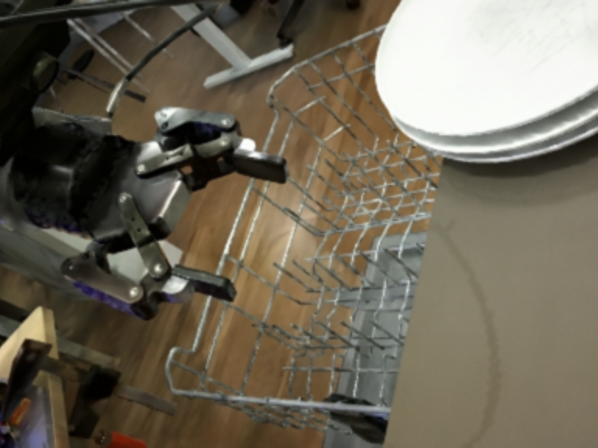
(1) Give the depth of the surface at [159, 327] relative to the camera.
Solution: about 7.1 ft
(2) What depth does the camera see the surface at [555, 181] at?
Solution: about 1.0 ft
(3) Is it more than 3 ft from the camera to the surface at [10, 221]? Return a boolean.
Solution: false
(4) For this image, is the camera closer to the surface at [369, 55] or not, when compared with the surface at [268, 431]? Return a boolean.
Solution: false
